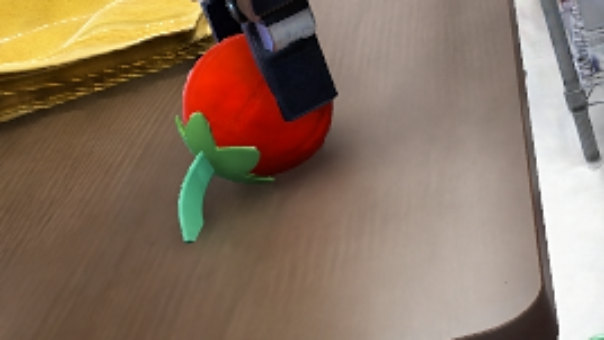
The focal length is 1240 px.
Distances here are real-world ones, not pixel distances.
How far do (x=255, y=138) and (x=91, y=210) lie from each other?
0.088 meters

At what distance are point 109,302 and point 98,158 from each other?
0.142 m

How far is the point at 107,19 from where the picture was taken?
637mm

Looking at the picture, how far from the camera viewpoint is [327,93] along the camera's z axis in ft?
1.381

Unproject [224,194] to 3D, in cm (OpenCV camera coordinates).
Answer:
(-2.7, 0.9, 44.2)

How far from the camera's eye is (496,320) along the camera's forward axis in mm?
304

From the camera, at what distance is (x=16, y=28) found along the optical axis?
723 mm

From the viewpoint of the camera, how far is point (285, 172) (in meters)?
0.441

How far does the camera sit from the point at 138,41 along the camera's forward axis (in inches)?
23.40

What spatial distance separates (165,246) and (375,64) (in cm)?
13.8

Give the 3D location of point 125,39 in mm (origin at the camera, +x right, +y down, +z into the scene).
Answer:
(-85, -63, 611)

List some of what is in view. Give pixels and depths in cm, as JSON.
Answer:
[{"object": "red plushie", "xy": [226, 109], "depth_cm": 41.6}]

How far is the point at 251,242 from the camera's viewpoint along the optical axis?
0.398 meters

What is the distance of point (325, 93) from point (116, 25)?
0.238 meters

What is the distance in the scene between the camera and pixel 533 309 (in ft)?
1.000
